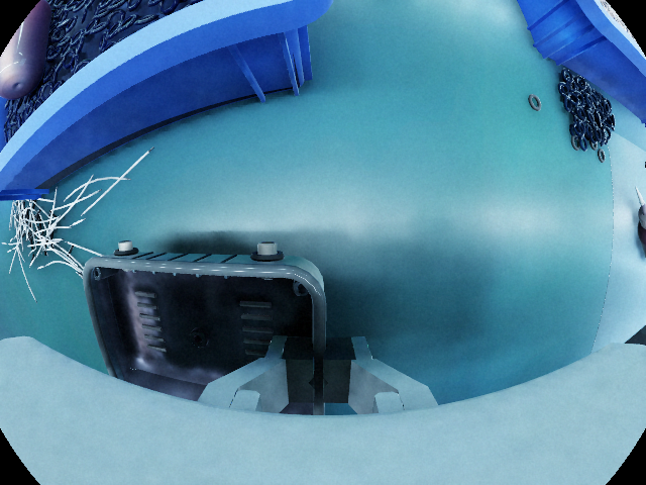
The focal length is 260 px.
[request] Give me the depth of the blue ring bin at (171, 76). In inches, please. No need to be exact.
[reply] 3 inches from the camera.
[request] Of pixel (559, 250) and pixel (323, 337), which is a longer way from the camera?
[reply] It's pixel (559, 250).
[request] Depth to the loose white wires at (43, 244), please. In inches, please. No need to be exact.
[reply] 4 inches.
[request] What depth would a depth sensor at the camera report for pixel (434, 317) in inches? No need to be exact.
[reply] About 5 inches.
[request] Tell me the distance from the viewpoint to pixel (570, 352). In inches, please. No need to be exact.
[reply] Roughly 5 inches.
